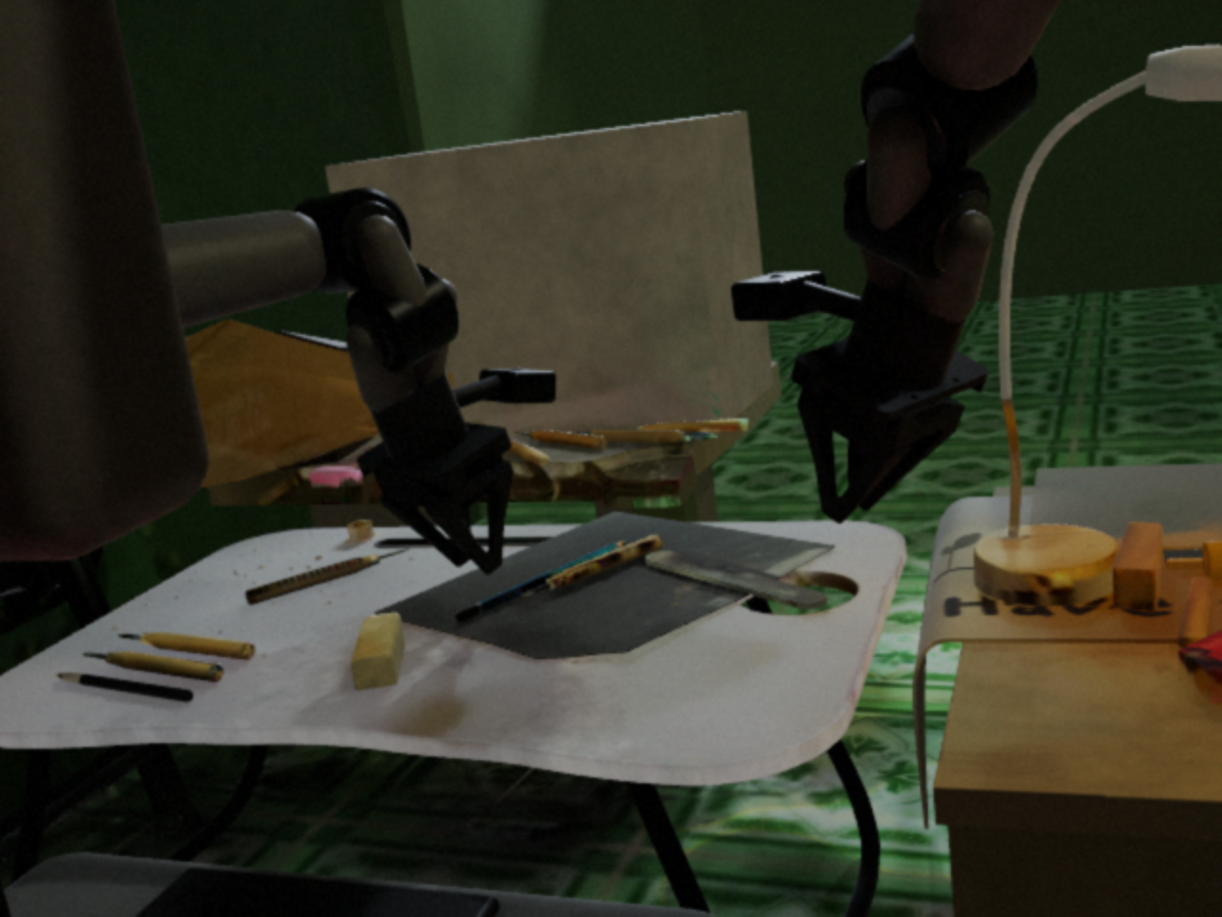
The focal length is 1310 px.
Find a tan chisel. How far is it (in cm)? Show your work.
Location: (338, 572)
Opposite edges: (246, 598), (408, 548)
Size in the image = sqrt((408 - 246)**2 + (598 - 548)**2) = 170 px
True size ~ 14.1 cm
Distance = focal length * true size / size in the image = 1310 * 14.1 / 170 = 108.7 cm
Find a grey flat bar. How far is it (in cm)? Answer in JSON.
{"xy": [724, 579], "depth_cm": 93.8}
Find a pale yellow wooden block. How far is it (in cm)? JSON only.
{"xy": [371, 650], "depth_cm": 85.0}
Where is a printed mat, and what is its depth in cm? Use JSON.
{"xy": [957, 616], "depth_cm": 88.5}
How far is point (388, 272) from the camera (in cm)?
81.2
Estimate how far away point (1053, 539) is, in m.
0.927
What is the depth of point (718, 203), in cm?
130.7
